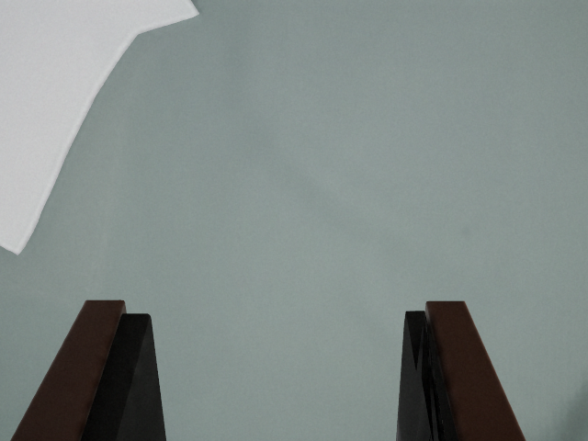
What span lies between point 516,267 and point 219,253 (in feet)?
0.32

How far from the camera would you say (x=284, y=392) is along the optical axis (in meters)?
0.28

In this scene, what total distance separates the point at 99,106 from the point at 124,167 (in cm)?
2.1

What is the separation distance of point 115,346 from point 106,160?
18.3 cm

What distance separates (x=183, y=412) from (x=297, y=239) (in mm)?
83

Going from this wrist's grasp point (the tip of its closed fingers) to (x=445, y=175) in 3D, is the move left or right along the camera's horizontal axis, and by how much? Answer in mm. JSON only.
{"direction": "right", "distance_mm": 49}

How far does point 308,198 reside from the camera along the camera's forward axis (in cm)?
24.9

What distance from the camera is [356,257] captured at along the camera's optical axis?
0.26 metres

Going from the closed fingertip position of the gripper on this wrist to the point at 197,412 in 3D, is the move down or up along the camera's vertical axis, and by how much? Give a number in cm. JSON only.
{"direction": "down", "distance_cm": 5.1}

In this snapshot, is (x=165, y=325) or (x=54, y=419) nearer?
(x=54, y=419)

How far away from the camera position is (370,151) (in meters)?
0.24

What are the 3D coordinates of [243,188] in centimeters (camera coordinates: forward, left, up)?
(25.1, 1.7, 1.0)

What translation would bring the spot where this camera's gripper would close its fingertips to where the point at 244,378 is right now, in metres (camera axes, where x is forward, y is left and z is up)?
(0.187, 0.016, -0.036)

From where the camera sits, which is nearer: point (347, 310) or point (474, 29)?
point (474, 29)

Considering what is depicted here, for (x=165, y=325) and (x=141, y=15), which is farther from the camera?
(x=165, y=325)

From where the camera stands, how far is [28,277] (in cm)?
27.3

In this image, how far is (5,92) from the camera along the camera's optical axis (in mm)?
247

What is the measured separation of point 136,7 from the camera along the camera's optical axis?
0.23 m

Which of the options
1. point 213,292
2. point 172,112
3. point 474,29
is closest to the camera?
point 474,29

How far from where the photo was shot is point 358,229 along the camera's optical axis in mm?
251

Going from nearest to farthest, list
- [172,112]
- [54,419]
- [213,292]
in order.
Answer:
[54,419]
[172,112]
[213,292]

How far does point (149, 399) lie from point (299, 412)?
20.4cm

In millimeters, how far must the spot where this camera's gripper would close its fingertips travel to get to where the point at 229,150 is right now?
163

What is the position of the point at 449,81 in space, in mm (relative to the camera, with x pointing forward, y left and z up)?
(230, -47, 42)

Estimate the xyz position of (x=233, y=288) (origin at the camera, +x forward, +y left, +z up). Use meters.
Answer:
(0.265, 0.021, -0.023)

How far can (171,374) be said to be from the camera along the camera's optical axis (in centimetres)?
28.1
